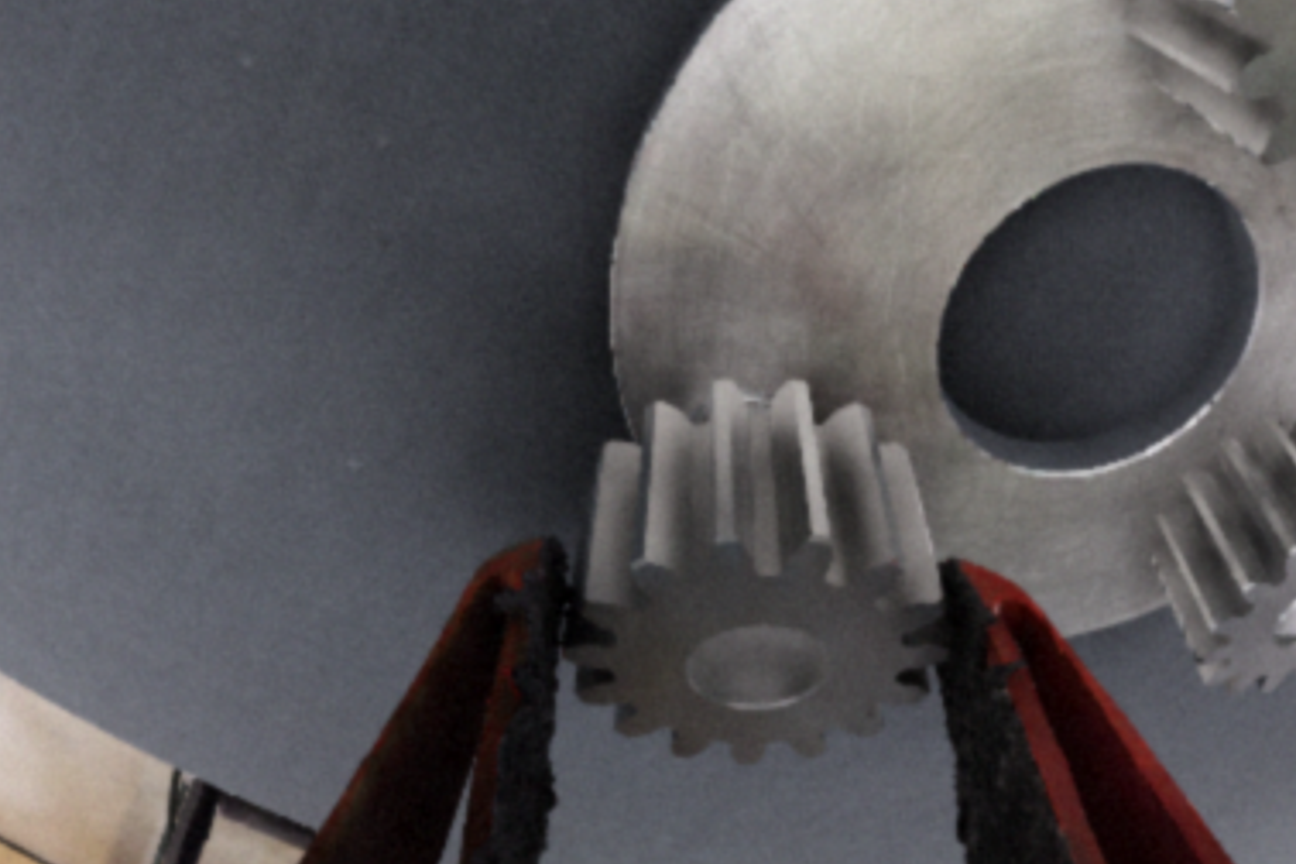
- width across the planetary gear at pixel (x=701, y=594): 0.038 m.
